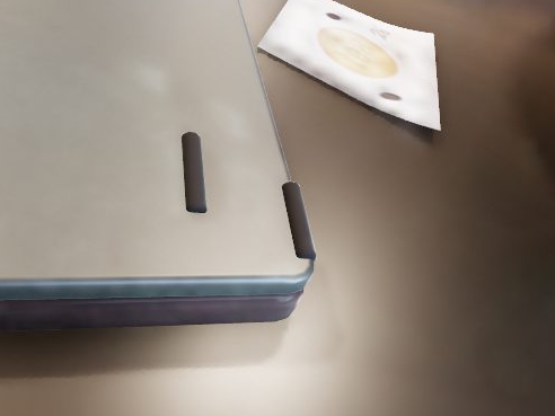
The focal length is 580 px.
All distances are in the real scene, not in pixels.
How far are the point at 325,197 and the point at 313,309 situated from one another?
2.06 inches

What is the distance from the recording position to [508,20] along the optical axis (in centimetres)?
38.1

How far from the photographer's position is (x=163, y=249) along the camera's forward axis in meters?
0.155

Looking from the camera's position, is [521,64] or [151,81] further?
[521,64]

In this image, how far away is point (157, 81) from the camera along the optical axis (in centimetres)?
20.3

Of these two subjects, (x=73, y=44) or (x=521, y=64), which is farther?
(x=521, y=64)

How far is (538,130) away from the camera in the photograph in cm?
29.7

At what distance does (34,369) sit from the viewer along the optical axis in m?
0.148

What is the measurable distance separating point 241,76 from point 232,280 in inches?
3.72

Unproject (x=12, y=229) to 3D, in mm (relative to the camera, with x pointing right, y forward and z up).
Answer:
(-68, 147, -6)

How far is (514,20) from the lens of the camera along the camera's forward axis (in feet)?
1.259

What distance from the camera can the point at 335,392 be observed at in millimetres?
166

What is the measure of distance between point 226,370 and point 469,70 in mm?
234

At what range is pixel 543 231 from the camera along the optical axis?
0.793 ft

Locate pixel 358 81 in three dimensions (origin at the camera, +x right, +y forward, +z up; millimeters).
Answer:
(38, 278, 60)

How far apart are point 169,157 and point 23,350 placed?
0.227 feet

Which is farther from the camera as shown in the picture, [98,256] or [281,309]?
[281,309]

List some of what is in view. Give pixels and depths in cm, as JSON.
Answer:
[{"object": "small white packet", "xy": [343, 49], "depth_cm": 29.4}]
